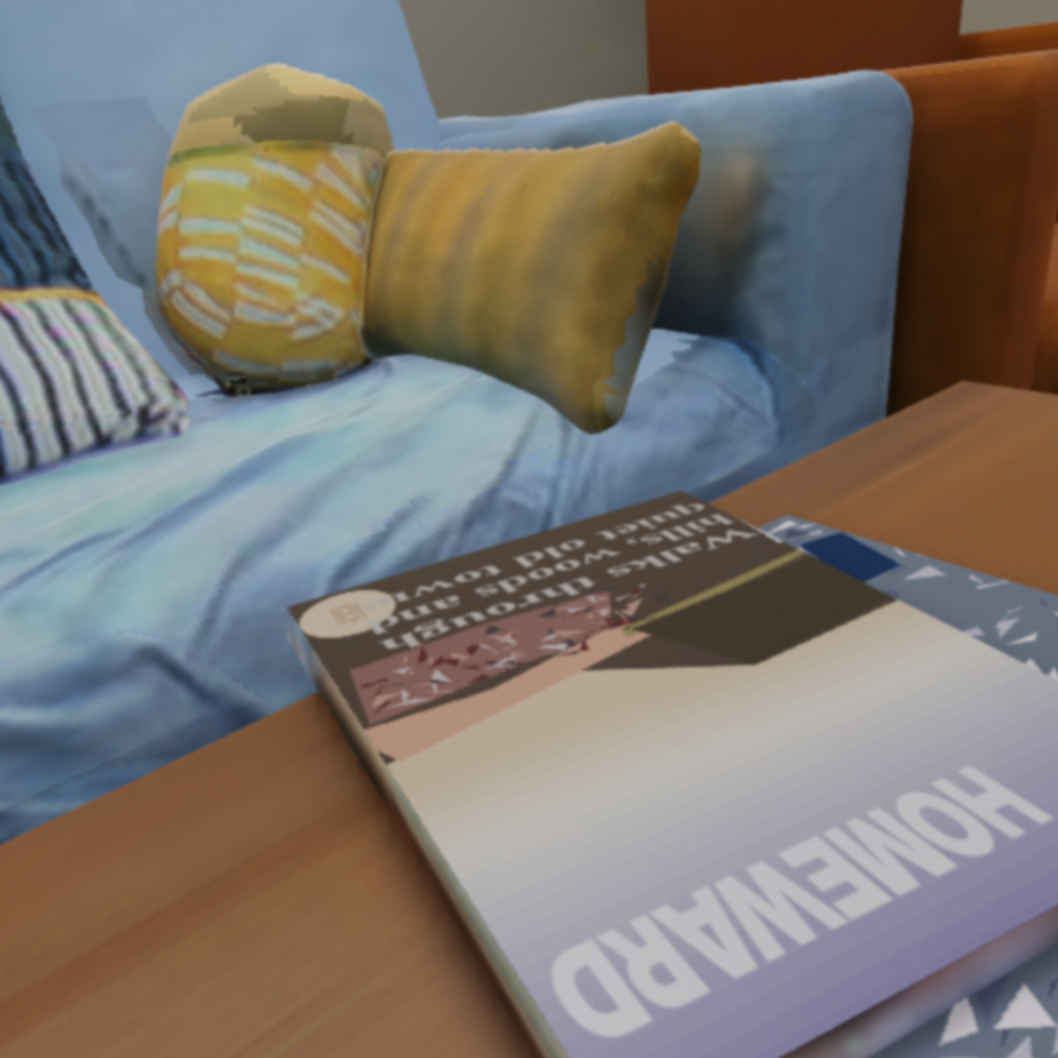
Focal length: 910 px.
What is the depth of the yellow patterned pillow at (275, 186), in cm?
90.2
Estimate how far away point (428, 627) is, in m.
0.362
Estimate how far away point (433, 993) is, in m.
0.231
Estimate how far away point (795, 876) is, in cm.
23.0
